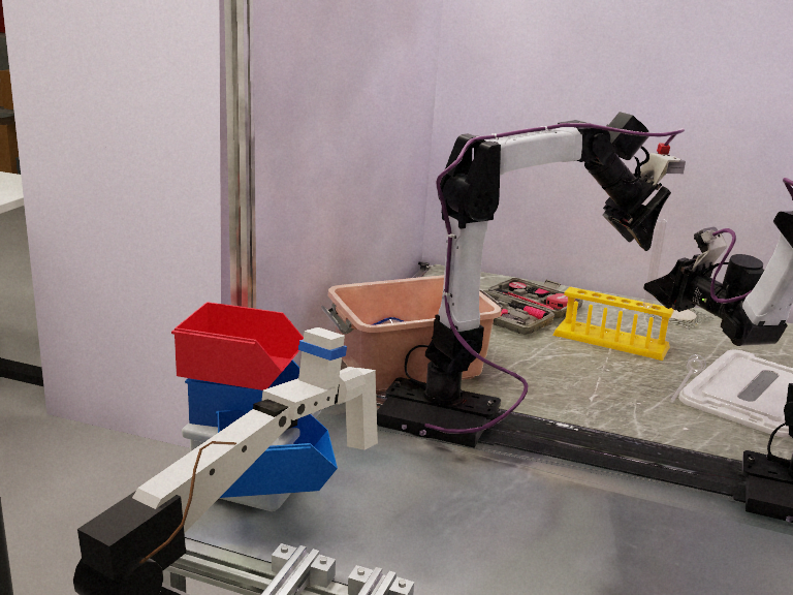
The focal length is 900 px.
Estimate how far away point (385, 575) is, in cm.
117.0
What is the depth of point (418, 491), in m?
1.38
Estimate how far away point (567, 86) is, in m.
2.10
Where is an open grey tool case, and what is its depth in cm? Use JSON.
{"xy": [512, 324], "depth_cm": 195.2}
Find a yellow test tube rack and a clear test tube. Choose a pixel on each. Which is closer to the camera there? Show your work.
Yellow test tube rack: at (577, 330), depth ≈ 195.8 cm
Clear test tube: at (652, 274), depth ≈ 173.2 cm
Comparison: 173.2 < 195.8
Closer to the camera: clear test tube
